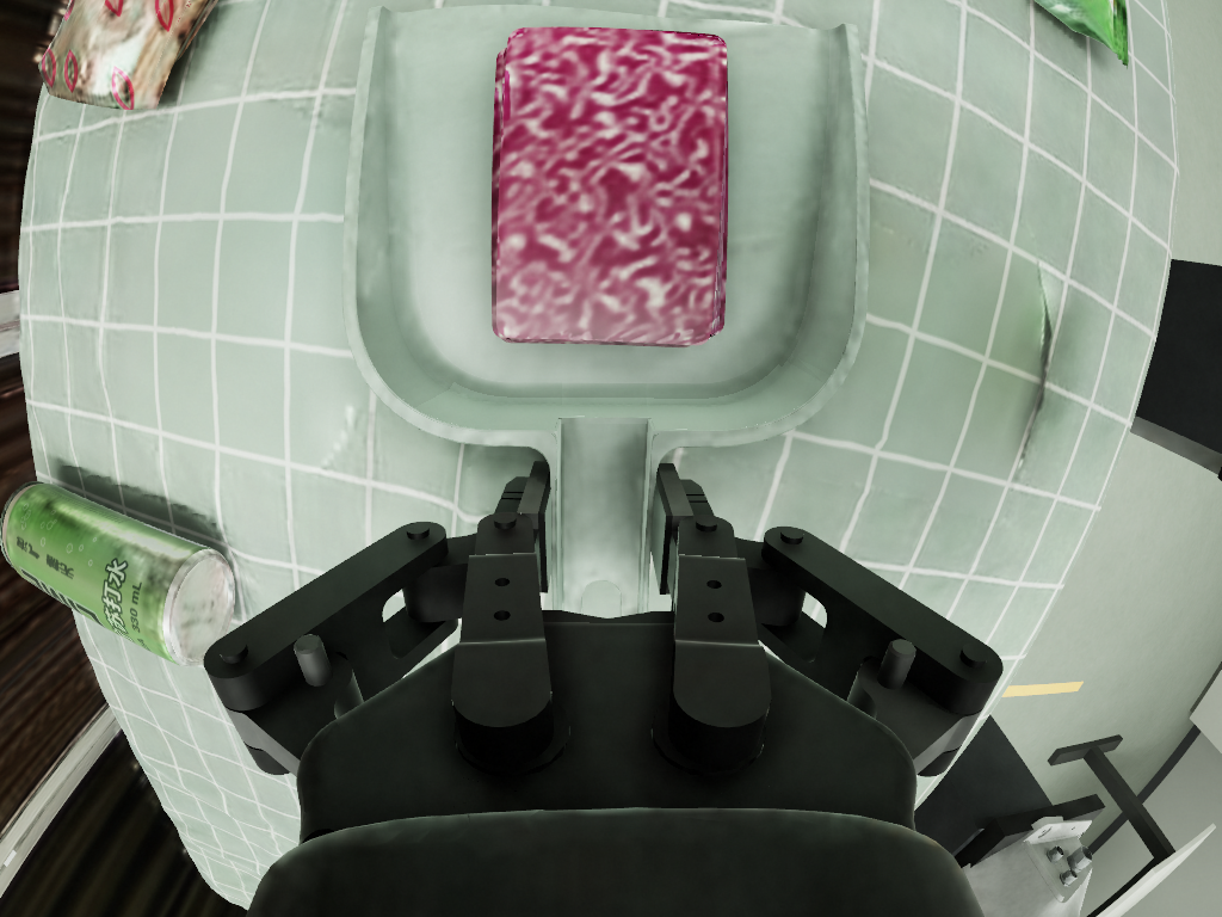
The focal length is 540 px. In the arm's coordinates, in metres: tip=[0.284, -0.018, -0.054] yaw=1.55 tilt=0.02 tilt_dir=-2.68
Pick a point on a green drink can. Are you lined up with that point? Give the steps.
Green drink can: at (190, 586)
Where the gripper would land: (604, 459)
Offset right in the picture ≈ -0.172 m
Offset up in the picture ≈ -0.050 m
Picture right, in the arm's axes = (cos(yaw), sin(yaw)) = (cos(1.55), sin(1.55)) = (0.021, 1.000)
Picture up, in the arm's axes = (-sin(yaw), cos(yaw)) = (-1.000, 0.021)
Move = offset right × picture right + offset up × picture up = -0.172 × (0.021, 1.000) + (-0.050) × (-1.000, 0.021) = (0.046, -0.173) m
New position = tip + move = (0.284, -0.018) + (0.046, -0.173) = (0.330, -0.191) m
Length of the move = √(0.046² + (-0.173)²) = 0.179 m
Lined up (within 0.02 m)? 0.179 ≥ 0.02, so no
